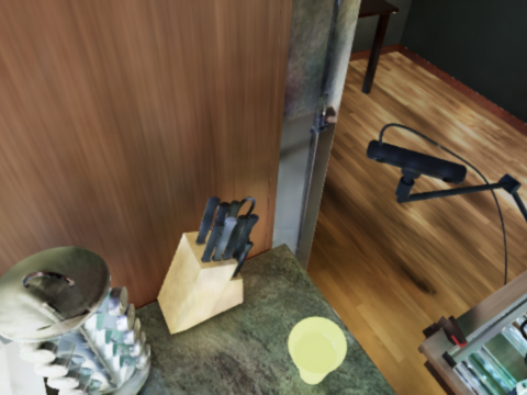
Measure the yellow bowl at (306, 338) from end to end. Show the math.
Real span ≈ 11.6 cm
Endpoints: (304, 319), (330, 371)
Span in pixels = √((330 − 304)² + (371 − 319)²) = 58 px
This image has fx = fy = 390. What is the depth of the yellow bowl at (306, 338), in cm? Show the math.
Distance = focal length × real span / span in pixels = 390 × 11.6 / 58 = 78.0 cm
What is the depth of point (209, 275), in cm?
81.6
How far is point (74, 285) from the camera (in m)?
0.60
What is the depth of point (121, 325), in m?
0.66
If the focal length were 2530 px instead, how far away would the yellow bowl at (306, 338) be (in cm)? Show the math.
Distance = focal length × real span / span in pixels = 2530 × 11.6 / 58 = 506.0 cm
